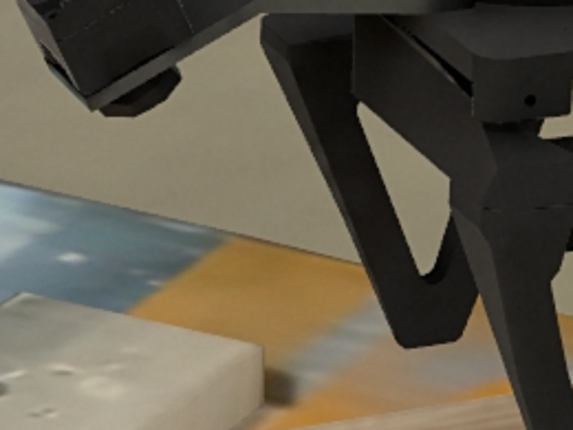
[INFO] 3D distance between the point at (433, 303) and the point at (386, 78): 4 inches
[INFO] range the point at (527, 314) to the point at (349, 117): 4 inches
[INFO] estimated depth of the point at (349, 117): 35 inches
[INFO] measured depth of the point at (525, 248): 32 inches
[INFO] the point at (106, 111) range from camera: 32 inches
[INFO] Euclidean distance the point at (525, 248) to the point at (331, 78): 4 inches
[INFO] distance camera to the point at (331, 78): 35 inches
